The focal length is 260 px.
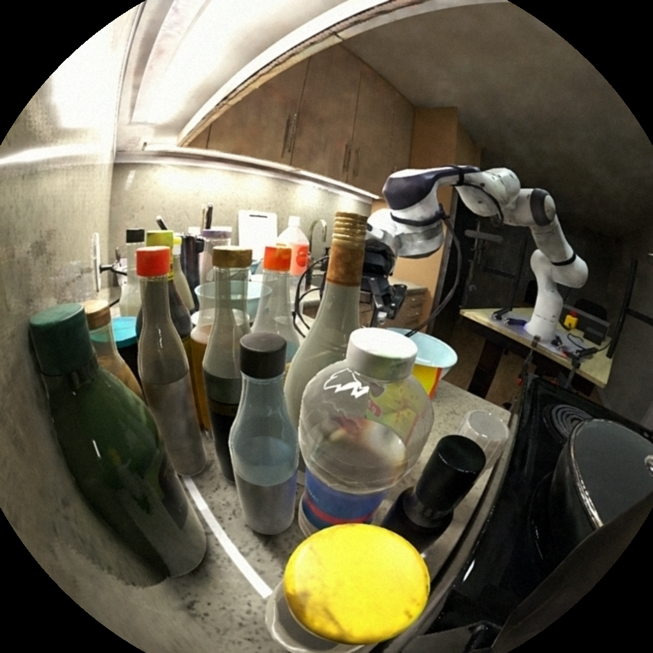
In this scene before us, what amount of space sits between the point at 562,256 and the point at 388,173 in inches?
53.34

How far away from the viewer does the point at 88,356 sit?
86 millimetres

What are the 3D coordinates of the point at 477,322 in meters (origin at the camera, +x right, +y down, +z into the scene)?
(0.603, -0.014, 0.904)

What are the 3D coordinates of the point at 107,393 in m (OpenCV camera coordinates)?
(-0.109, 0.034, 0.093)

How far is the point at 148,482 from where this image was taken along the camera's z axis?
0.098 meters

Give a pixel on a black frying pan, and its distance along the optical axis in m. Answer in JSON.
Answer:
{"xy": [558, 502], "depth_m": 0.124}

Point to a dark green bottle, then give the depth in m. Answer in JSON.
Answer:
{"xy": [110, 435], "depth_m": 0.084}

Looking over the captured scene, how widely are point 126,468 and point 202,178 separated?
136.1 centimetres

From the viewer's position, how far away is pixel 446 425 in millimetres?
381

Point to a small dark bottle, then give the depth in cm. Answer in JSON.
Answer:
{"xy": [427, 525], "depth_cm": 13.0}

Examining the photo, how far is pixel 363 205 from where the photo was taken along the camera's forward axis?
6.377 ft

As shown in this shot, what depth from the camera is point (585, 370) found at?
495mm

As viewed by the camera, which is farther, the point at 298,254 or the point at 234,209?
the point at 234,209

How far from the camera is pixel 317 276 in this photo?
66.12 inches

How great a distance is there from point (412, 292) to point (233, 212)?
1.215 metres

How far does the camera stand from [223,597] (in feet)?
0.382

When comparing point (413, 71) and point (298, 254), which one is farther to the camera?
point (413, 71)

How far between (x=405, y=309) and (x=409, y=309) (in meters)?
0.070

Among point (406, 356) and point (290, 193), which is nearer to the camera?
point (406, 356)

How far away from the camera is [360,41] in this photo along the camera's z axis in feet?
2.675
